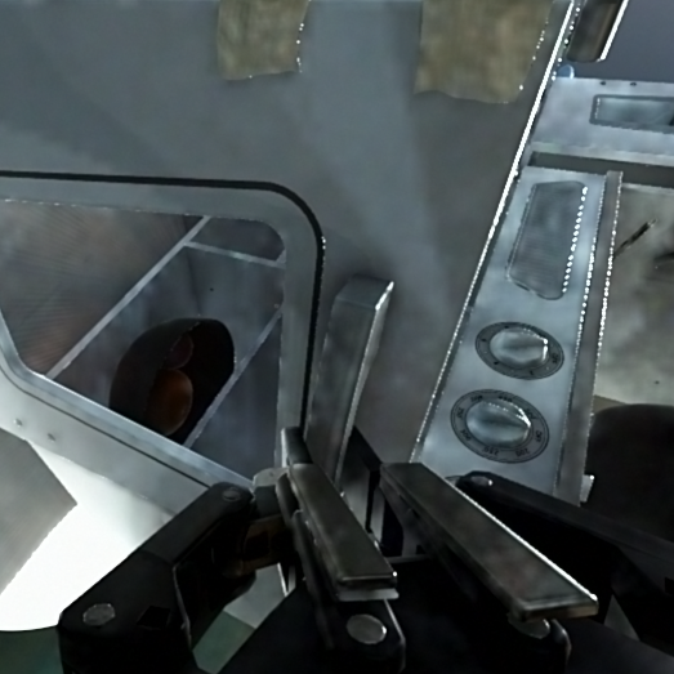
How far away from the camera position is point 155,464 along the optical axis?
9.89 inches

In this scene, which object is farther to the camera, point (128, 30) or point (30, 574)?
point (30, 574)

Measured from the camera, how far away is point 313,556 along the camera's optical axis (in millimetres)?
86

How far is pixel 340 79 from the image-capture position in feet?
0.421

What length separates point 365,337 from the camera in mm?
138

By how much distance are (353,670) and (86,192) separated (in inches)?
6.94

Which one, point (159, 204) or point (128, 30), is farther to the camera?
point (159, 204)

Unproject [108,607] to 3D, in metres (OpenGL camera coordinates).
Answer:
(-0.041, -0.049, -0.071)

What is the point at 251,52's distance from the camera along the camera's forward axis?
13.0 centimetres

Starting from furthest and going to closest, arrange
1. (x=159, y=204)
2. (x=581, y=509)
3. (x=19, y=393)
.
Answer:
(x=19, y=393), (x=159, y=204), (x=581, y=509)

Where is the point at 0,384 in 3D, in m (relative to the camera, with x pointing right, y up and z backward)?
(-0.225, -0.034, -0.271)

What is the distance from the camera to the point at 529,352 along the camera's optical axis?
0.370m

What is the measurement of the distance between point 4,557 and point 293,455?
48.1 cm

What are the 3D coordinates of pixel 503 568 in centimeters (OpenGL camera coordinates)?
(2.6, -3.9, -7.9)

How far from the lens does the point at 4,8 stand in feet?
0.477

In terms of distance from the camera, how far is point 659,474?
373mm

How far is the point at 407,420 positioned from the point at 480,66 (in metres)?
0.103

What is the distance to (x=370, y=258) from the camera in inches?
5.83

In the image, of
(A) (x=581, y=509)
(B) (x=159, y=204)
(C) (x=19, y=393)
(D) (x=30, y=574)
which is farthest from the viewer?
(D) (x=30, y=574)

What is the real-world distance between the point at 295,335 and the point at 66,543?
53.8 centimetres

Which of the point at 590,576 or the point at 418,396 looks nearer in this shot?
the point at 590,576

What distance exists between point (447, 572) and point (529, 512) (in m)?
0.037

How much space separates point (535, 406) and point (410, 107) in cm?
26.7
